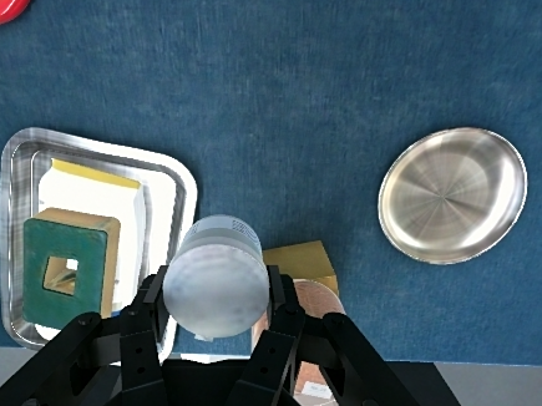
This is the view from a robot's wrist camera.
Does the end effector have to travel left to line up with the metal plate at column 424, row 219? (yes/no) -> no
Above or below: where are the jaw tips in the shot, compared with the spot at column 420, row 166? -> below
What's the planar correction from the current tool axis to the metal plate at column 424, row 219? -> 0.195 meters to the right / 0.025 meters down
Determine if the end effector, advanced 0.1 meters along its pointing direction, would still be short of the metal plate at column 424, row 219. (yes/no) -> yes
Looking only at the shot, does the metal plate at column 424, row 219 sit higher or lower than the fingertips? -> higher
